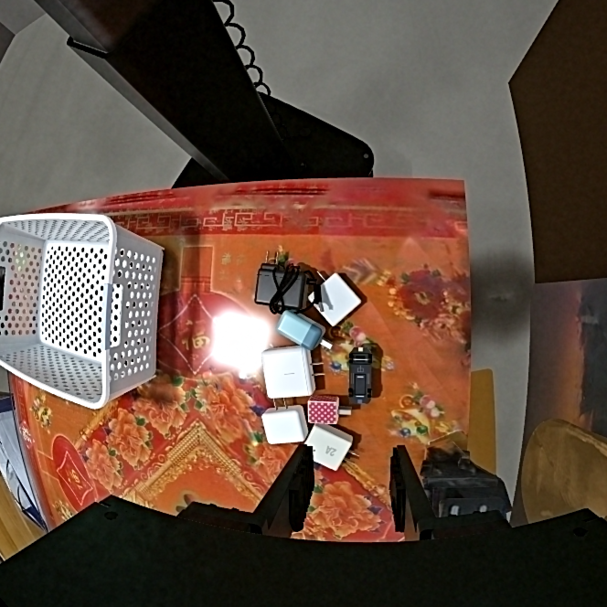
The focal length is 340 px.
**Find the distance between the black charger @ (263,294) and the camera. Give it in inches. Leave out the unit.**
15.1

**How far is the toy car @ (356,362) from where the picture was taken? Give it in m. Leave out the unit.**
0.372

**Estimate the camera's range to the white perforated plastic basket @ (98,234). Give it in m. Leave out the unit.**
0.401

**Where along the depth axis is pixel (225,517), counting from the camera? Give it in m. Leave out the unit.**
0.090

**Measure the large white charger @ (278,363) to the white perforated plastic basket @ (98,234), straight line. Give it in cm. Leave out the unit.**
29.9

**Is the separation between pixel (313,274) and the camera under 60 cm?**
Yes.

